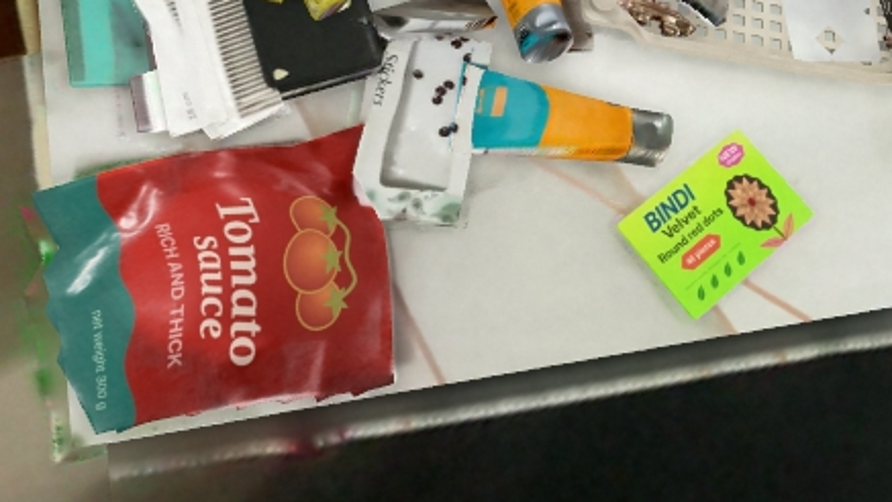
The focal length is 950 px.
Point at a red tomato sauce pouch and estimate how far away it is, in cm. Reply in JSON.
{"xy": [219, 245], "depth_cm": 57.1}
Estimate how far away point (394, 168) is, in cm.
61.6
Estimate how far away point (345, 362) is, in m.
0.568
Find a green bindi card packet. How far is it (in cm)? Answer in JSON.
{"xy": [709, 227], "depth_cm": 64.1}
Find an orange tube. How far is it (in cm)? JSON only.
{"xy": [543, 9], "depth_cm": 63.2}
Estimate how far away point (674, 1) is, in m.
0.692
